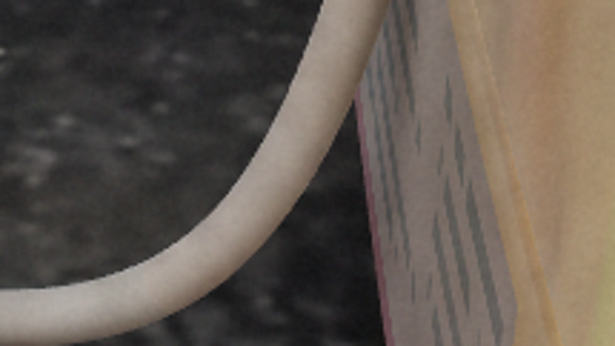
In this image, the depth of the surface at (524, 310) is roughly 255 millimetres.
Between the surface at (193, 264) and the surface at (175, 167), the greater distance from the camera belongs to the surface at (175, 167).
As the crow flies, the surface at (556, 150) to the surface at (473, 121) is 50 millimetres.
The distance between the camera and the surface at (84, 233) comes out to 453 millimetres.
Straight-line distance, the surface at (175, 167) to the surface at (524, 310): 223 millimetres.
